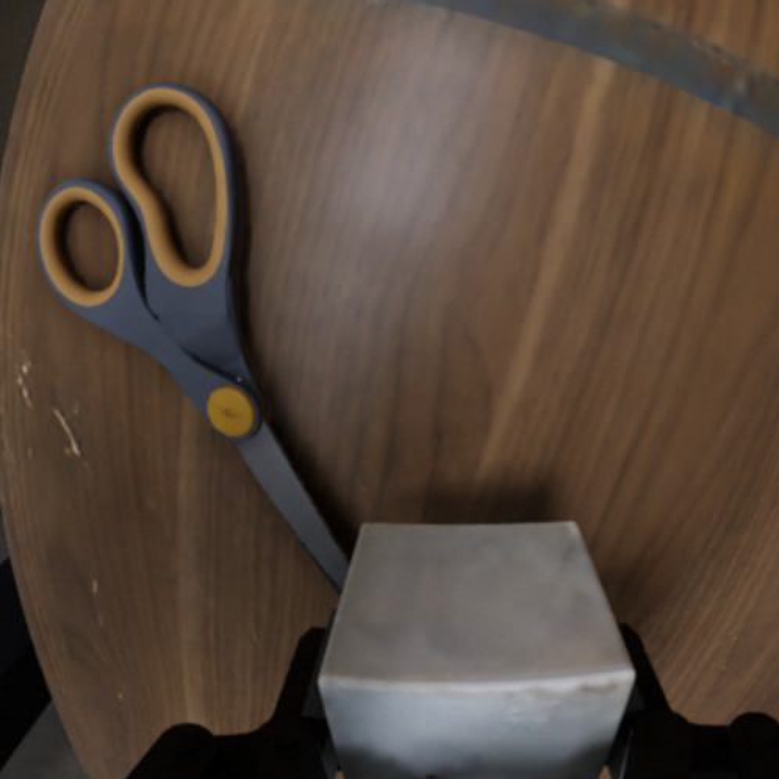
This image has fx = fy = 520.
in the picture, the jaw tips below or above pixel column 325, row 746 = Above
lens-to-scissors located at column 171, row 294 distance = 15 centimetres
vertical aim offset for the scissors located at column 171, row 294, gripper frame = Up 8 centimetres
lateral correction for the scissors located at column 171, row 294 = Left
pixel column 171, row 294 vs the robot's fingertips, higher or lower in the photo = Higher
